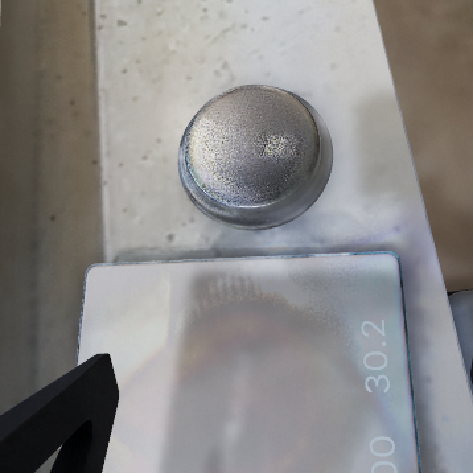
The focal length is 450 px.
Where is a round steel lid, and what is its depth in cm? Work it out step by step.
Location: (254, 151)
Opposite edges: (178, 157), (332, 157)
Size in pixels = 332 - 178 = 154 px
True size ~ 6.9 cm
Depth = focal length * true size / size in pixels = 450 * 6.9 / 154 = 20.2 cm
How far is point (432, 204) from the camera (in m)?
1.081
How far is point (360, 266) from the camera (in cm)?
16.7
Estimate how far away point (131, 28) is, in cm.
22.7
